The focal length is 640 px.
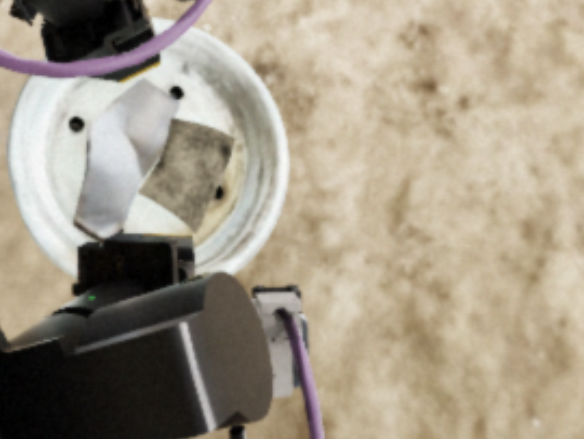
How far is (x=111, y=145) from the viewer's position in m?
0.44

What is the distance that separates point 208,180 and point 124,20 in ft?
0.49

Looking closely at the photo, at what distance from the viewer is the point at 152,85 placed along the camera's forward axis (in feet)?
1.55

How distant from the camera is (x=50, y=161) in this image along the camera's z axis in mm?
434

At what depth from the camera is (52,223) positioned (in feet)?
1.33

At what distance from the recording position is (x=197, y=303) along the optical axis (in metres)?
0.24

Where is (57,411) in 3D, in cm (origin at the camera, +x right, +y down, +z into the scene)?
(-8.7, 7.0, 23.2)

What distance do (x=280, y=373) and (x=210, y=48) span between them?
0.24m

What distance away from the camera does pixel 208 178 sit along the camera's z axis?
0.47 metres

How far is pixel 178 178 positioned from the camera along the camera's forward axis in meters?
0.46

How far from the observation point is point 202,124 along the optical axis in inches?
18.59

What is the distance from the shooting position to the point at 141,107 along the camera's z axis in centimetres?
46.6

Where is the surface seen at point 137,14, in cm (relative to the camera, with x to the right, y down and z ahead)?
(-9.7, -12.7, 37.5)

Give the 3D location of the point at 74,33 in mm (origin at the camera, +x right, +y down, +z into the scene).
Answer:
(-137, -116, 373)
